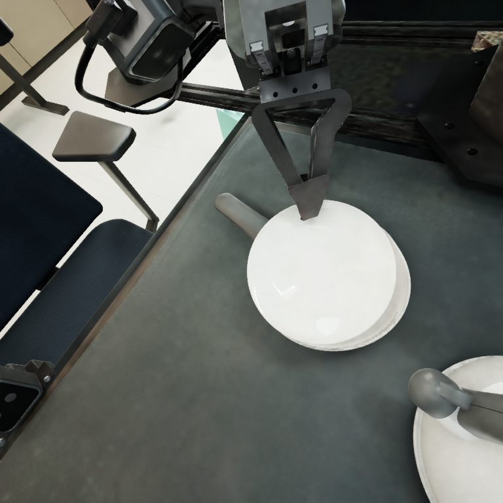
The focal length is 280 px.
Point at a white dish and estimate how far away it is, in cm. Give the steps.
Position in the image: (349, 256)
Edge pixels: (248, 285), (395, 261)
Size in the image = √((395 − 248)² + (285 − 261)²) = 149 px
Real size ≈ 9.8 cm
Depth = focal length × real size / size in the image = 280 × 9.8 / 149 = 18.4 cm
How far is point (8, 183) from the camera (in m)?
0.617
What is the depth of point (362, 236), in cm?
19.2
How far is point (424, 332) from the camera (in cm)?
21.8
